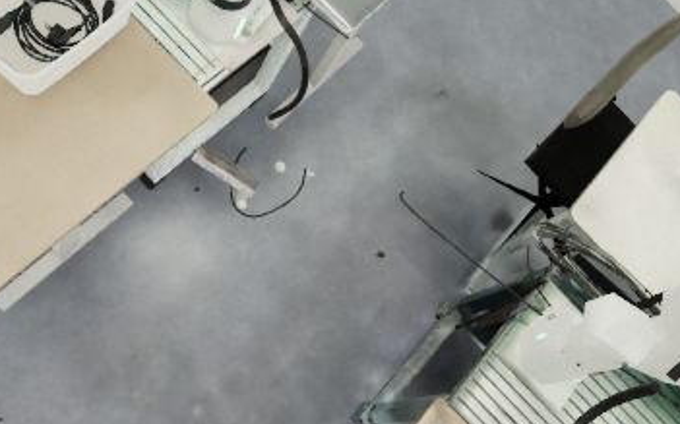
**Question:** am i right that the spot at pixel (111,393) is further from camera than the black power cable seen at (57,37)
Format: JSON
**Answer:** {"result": true}

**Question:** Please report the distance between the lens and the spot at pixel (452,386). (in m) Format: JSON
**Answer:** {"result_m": 2.51}

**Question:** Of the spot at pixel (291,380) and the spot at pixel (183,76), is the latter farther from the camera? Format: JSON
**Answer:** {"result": false}

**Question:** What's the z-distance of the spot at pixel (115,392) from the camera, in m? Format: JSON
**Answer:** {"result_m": 2.12}

